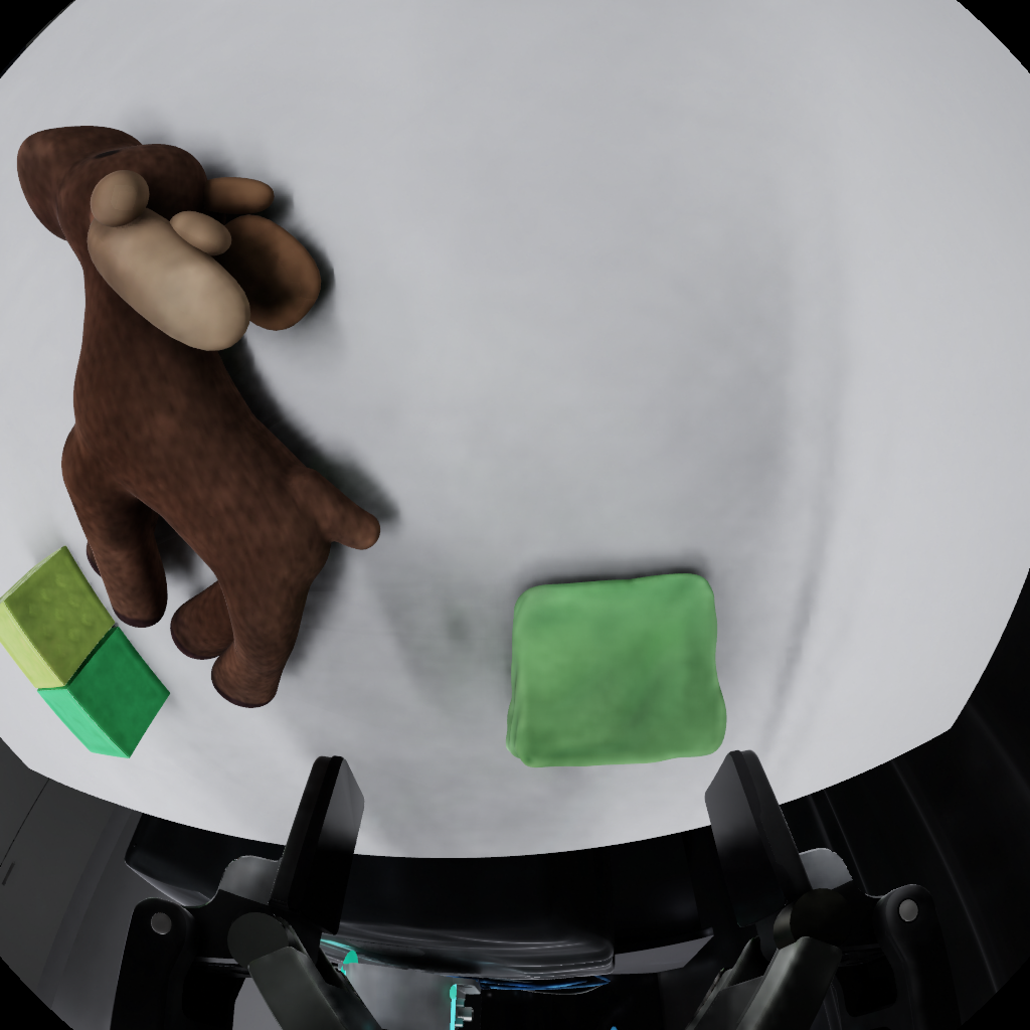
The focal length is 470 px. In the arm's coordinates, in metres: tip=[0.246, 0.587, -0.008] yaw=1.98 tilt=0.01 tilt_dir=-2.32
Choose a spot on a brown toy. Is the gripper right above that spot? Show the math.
Brown toy: pixel (145, 430)
Going straight down, the gripper lands at: (528, 571)
Gap right in the image: about -0.104 m
Gap up in the image: about 0.075 m
Image right, in the arm's axes = (cos(yaw), sin(yaw)) = (cos(1.98), sin(1.98)) = (-0.398, 0.917)
Image up, in the arm's axes = (-sin(yaw), cos(yaw)) = (-0.917, -0.398)
Move = gap right * image right + gap up * image up = -0.104 * (-0.398, 0.917) + 0.075 * (-0.917, -0.398) = (-0.027, -0.125) m
Goal = tip + move = (0.246, 0.587) + (-0.027, -0.125) = (0.219, 0.462) m
Length of the move = sqrt((-0.027)^2 + (-0.125)^2) = 0.128 m
Lined up (within 0.02 m)? 0.128 >= 0.02, so no
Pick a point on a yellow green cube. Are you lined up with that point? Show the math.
Yellow green cube: pixel (59, 633)
Going straight down, the gripper lands at: (528, 571)
Gap right in the image: about -0.241 m
Gap up in the image: about -0.026 m
Image right, in the arm's axes = (cos(yaw), sin(yaw)) = (cos(1.98), sin(1.98)) = (-0.398, 0.917)
Image up, in the arm's axes = (-sin(yaw), cos(yaw)) = (-0.917, -0.398)
Move = gap right * image right + gap up * image up = -0.241 * (-0.398, 0.917) + (-0.026) * (-0.917, -0.398) = (0.120, -0.211) m
Goal = tip + move = (0.246, 0.587) + (0.120, -0.211) = (0.366, 0.376) m
Length of the move = sqrt(0.120^2 + (-0.211)^2) = 0.243 m
Lined up (within 0.02 m)? 0.243 >= 0.02, so no
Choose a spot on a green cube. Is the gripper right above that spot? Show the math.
Green cube: pixel (102, 703)
Going straight down, the gripper lands at: (528, 571)
Gap right in the image: about -0.228 m
Gap up in the image: about -0.068 m
Image right, in the arm's axes = (cos(yaw), sin(yaw)) = (cos(1.98), sin(1.98)) = (-0.398, 0.917)
Image up, in the arm's axes = (-sin(yaw), cos(yaw)) = (-0.917, -0.398)
Move = gap right * image right + gap up * image up = -0.228 * (-0.398, 0.917) + (-0.068) * (-0.917, -0.398) = (0.153, -0.182) m
Goal = tip + move = (0.246, 0.587) + (0.153, -0.182) = (0.399, 0.405) m
Length of the move = sqrt(0.153^2 + (-0.182)^2) = 0.238 m
Lined up (within 0.02 m)? 0.238 >= 0.02, so no
